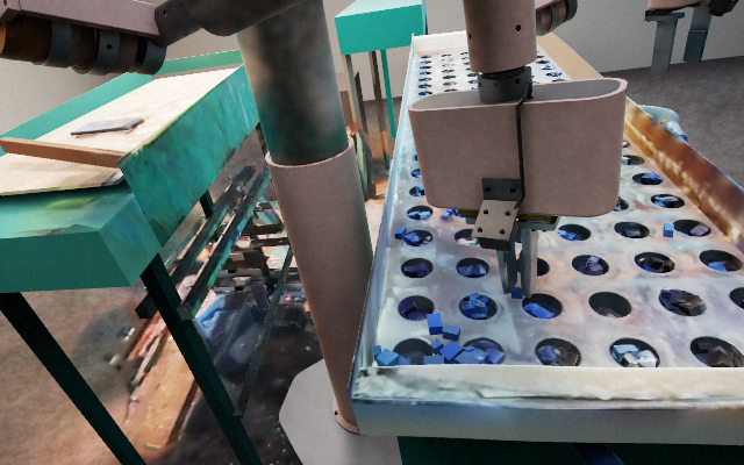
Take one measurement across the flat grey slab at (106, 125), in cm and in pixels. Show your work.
Physical size ≈ 15.8 cm
Edges: (75, 129), (144, 122)
Size in pixels = sqrt((144 - 75)^2 + (129 - 122)^2) = 69 px
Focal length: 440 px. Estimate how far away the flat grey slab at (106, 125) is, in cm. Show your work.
Depth = focal length * physical size / size in pixels = 440 * 15.8 / 69 = 100.8 cm
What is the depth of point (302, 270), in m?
0.964
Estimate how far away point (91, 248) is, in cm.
65.1
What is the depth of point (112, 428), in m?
1.140
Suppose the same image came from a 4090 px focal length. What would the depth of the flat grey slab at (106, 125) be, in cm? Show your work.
Depth = focal length * physical size / size in pixels = 4090 * 15.8 / 69 = 936.6 cm
